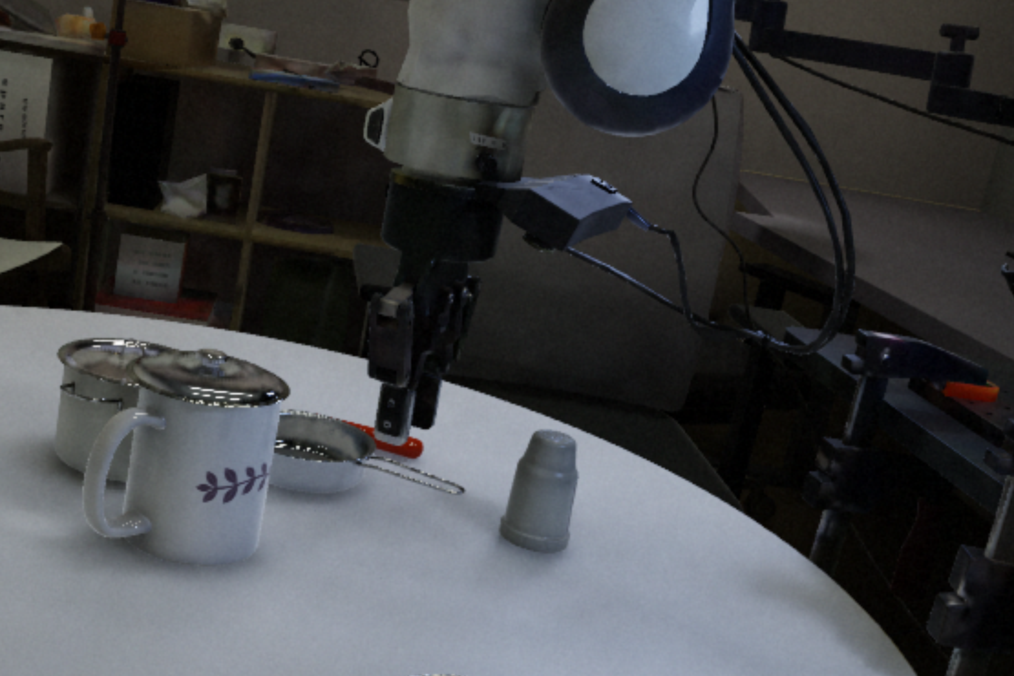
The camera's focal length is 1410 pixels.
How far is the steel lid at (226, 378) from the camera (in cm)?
84.2
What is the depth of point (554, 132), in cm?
214.3
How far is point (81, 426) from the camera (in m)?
0.89
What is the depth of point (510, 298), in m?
2.20
